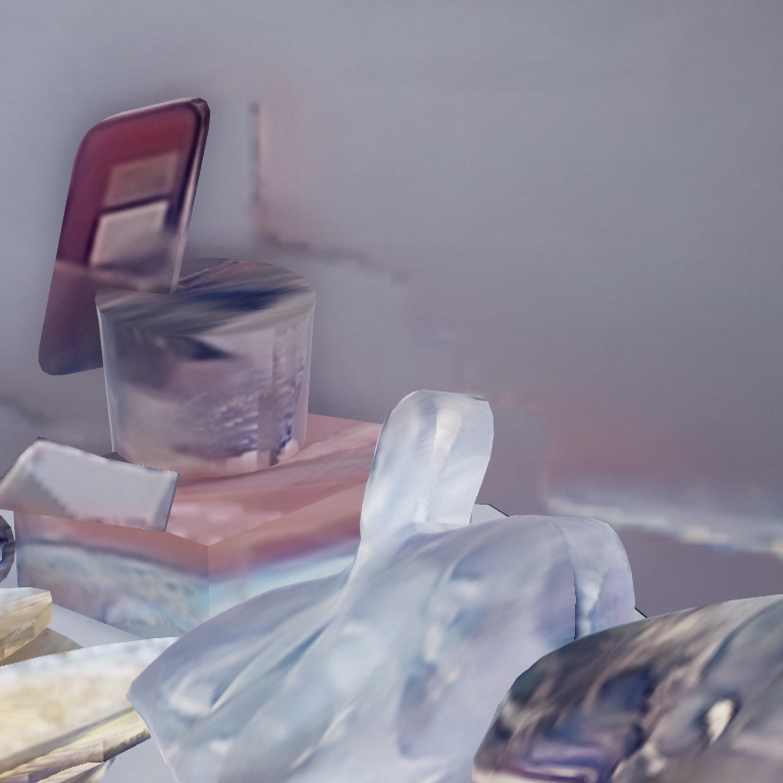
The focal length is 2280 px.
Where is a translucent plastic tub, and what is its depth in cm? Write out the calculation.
Pixel: (189, 399)
Opposite edges: (52, 276), (315, 295)
Span in the image = √((315 − 52)² + (295 − 276)²) = 264 px
Real span ≈ 11.7 cm
Depth = focal length × real span ÷ span in the image = 2280 × 11.7 ÷ 264 = 101.0 cm
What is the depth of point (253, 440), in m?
0.967
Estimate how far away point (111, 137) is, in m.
0.986
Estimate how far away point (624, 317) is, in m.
1.026
